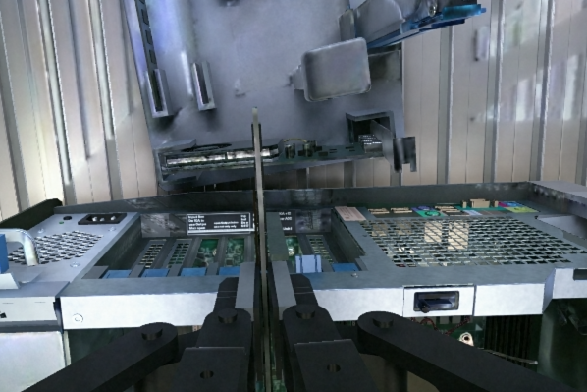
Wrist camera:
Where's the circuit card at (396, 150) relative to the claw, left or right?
Right

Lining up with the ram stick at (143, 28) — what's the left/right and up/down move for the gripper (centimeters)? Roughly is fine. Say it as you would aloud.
Left by eight centimetres; up by twelve centimetres

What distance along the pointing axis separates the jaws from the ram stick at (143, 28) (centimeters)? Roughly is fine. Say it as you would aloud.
Nineteen centimetres

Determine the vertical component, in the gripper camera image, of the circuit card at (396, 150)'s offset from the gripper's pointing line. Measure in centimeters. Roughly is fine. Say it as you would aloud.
Up by four centimetres

